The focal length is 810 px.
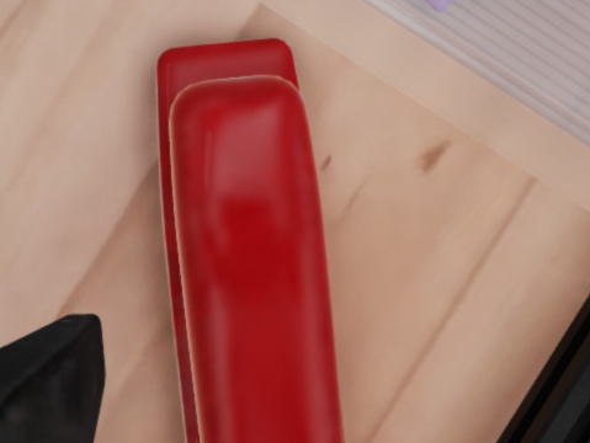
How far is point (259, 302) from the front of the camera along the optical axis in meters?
0.176

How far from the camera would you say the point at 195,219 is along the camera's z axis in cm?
17.4

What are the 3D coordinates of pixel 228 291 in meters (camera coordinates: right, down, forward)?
(-0.014, 0.015, 0.175)

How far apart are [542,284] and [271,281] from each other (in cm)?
10.6

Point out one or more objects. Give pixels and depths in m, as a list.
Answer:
- red stapler (238,246): 0.174 m

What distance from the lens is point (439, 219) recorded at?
0.241 metres

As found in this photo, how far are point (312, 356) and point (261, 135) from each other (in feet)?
0.164

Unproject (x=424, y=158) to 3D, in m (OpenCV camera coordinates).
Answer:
(0.038, -0.019, 0.239)

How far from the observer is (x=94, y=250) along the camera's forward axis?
231 mm

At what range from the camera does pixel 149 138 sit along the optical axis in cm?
23.0

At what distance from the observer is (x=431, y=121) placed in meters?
0.239

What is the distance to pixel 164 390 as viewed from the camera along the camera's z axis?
235 mm

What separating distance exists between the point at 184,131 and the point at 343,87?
0.240 feet

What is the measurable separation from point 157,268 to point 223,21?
0.241 feet

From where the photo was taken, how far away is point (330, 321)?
184 millimetres
